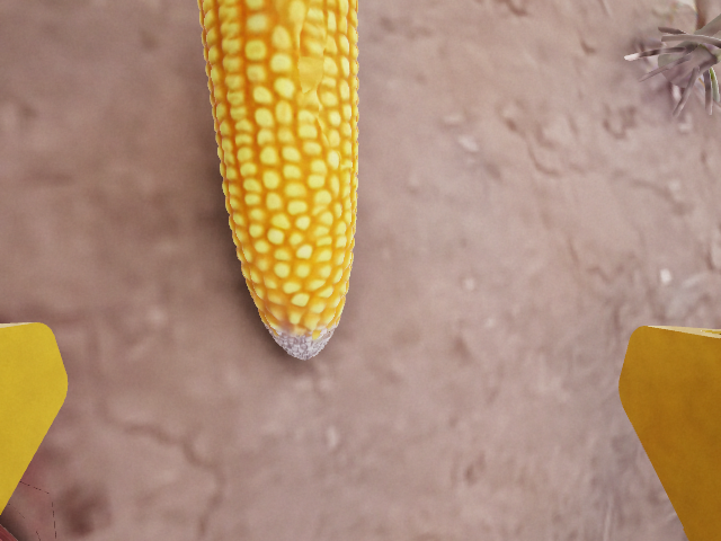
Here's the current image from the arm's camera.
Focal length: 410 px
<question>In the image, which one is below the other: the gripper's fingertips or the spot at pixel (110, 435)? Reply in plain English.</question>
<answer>The spot at pixel (110, 435) appears below the gripper's fingertips in the image.</answer>
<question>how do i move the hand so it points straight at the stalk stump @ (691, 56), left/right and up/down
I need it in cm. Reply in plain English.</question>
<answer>23.4 cm to the right and 8.2 cm up should do it.</answer>
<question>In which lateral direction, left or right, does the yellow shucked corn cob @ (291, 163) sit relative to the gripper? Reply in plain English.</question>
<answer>Left, judging by the image.</answer>
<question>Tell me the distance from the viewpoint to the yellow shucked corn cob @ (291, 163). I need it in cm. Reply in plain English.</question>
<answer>The yellow shucked corn cob @ (291, 163) sits about 12.9 cm away.</answer>
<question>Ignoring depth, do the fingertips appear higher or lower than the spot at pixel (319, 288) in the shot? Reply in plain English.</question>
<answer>In the shot, the fingertips appear lower than the spot at pixel (319, 288).</answer>
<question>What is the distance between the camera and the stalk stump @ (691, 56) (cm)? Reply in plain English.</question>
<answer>28.8 cm, roughly.</answer>
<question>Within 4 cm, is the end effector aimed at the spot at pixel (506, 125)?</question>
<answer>no</answer>
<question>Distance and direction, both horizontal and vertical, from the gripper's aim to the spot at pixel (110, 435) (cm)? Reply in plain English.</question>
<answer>Move the gripper 8.4 cm to the left and 6.4 cm down.</answer>
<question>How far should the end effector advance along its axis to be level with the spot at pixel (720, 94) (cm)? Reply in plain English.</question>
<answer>27.9 cm from the fingertips.</answer>
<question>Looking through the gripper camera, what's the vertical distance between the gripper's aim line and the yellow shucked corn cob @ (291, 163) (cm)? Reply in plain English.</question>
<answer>Target offset 2.8 cm up.</answer>
